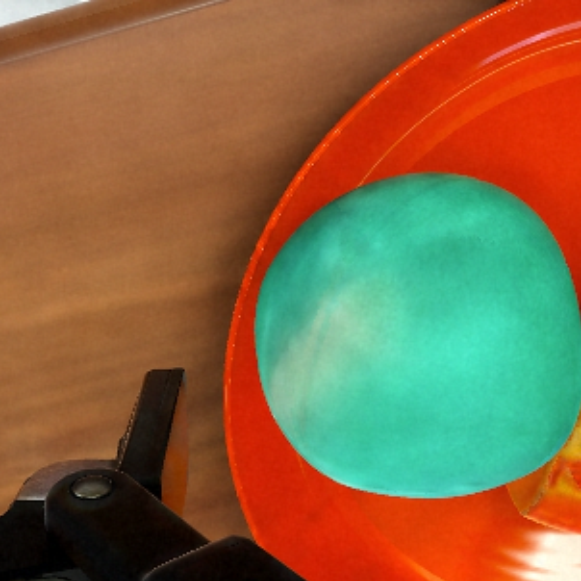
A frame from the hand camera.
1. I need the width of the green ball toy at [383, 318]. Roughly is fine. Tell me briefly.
Probably around 2 inches.
